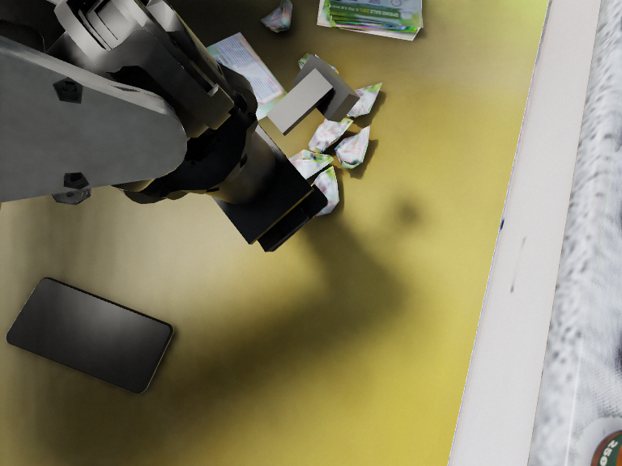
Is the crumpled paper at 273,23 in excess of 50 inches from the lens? Nope
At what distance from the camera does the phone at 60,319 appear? 14.2 inches
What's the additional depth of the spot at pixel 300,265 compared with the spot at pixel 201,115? 10.9 inches
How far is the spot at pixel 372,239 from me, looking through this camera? 16.7 inches
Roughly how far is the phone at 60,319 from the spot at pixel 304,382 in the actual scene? 10.8 inches
